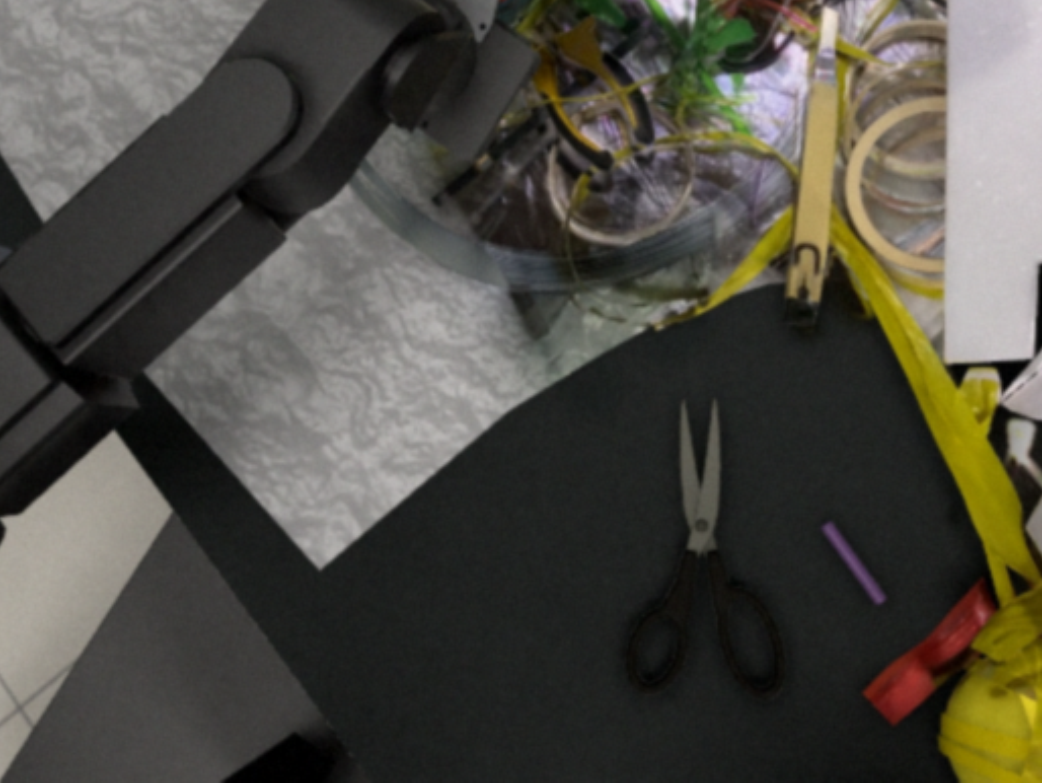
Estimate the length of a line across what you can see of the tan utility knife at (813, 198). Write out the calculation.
True span ~ 18.3 cm
Edges: (800, 324), (833, 10)
Apparent span = sqrt((833 - 800)**2 + (324 - 10)**2) = 316 px
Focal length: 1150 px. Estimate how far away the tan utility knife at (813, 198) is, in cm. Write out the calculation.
Depth = focal length * true span / apparent span = 1150 * 18.3 / 316 = 66.6 cm
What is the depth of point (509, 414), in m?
0.68
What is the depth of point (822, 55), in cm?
66.0
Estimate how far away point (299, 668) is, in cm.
67.3
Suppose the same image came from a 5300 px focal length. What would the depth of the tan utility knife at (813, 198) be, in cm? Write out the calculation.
Depth = focal length * true span / apparent span = 5300 * 18.3 / 316 = 306.9 cm
